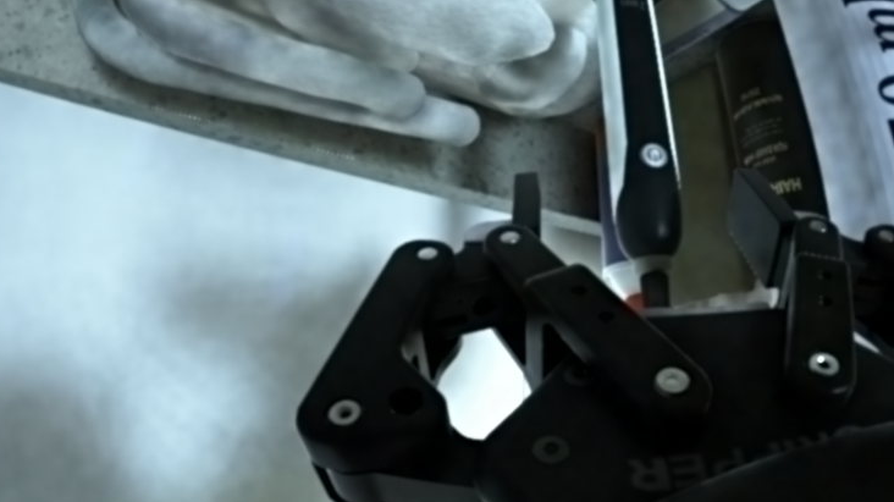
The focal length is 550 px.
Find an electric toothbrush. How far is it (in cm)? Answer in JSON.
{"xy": [645, 127], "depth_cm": 19.1}
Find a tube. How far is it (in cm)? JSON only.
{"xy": [704, 5], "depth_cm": 25.0}
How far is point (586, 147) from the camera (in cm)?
42.5
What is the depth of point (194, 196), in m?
0.27
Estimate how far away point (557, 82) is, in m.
0.30
